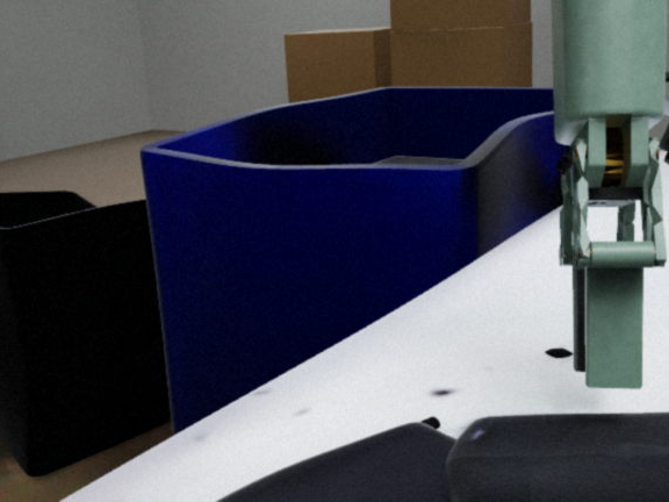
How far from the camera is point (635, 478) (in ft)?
1.03

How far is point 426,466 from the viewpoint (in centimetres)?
36.0

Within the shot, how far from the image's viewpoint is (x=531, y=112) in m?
1.76

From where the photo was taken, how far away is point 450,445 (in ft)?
1.25

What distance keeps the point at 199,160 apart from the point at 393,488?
995 millimetres

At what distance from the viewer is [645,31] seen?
352 millimetres

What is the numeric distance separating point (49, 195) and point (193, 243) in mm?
942

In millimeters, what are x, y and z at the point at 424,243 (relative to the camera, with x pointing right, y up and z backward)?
(112, 9, -1076)

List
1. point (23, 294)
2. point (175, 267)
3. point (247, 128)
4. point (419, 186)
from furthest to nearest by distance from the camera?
point (23, 294) → point (247, 128) → point (175, 267) → point (419, 186)

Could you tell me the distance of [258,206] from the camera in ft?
3.98

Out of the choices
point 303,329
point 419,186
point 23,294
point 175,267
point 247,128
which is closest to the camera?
point 419,186

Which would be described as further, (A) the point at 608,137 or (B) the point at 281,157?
(B) the point at 281,157

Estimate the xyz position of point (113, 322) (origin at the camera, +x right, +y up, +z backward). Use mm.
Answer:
(-467, -151, -1809)

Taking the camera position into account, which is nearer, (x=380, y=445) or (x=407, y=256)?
(x=380, y=445)

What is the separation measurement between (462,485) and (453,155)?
1.61 meters

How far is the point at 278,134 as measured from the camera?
1.64m

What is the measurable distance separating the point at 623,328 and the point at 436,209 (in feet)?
2.28

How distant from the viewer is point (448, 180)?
3.425ft

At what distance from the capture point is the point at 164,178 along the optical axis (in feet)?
4.41

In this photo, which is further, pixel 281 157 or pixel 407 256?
pixel 281 157

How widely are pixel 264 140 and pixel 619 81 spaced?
129.1 centimetres

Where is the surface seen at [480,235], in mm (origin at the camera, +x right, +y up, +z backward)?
(182, 20, -1080)

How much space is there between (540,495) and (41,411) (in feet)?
5.29
